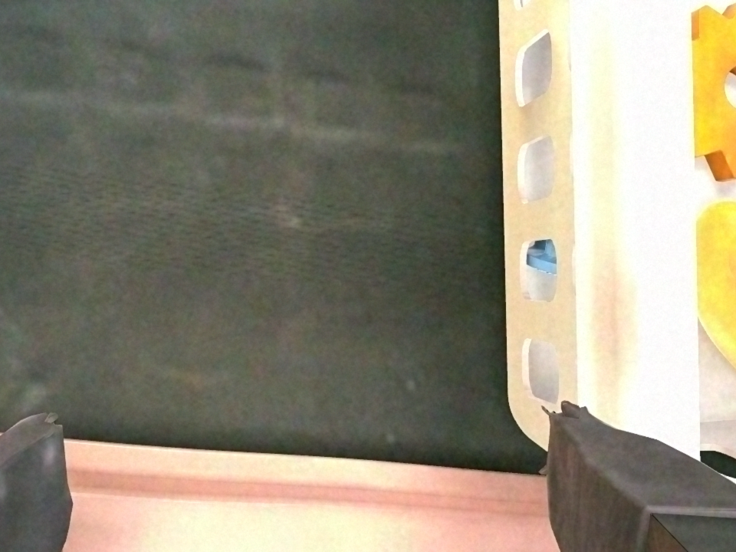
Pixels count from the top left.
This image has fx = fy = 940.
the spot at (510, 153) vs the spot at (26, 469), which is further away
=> the spot at (510, 153)
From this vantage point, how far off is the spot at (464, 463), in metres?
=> around 0.267 meters
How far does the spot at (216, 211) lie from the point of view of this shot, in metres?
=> around 0.248 meters
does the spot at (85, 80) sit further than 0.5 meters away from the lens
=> no
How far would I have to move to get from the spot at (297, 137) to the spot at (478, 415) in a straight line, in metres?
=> around 0.094 meters
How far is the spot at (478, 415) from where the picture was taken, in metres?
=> around 0.268 meters
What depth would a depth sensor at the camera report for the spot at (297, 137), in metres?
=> around 0.254 meters
